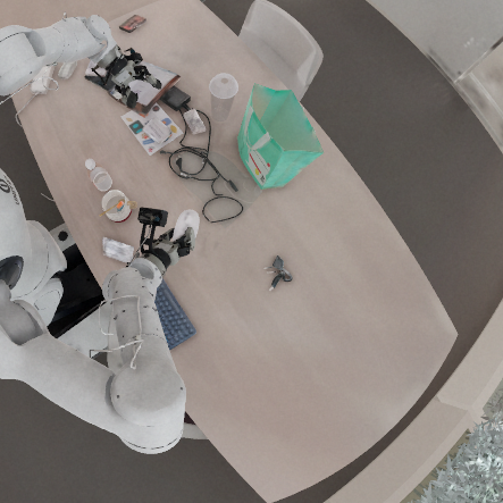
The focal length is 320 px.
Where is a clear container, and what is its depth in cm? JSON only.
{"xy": [218, 109], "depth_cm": 103.6}
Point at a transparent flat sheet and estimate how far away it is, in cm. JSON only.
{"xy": [232, 204], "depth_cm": 105.2}
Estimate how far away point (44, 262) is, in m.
0.769
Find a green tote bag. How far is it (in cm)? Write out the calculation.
Pixel: (271, 115)
Opposite edges: (248, 98), (298, 173)
Span in pixels = sqrt((298 - 248)^2 + (173 - 98)^2) = 90 px
True span: about 27.5 cm
Distance = focal length * true span / span in pixels = 320 * 27.5 / 90 = 97.8 cm
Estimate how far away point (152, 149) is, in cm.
107.1
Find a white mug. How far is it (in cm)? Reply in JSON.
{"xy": [108, 201], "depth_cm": 100.0}
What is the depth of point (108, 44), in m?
0.693
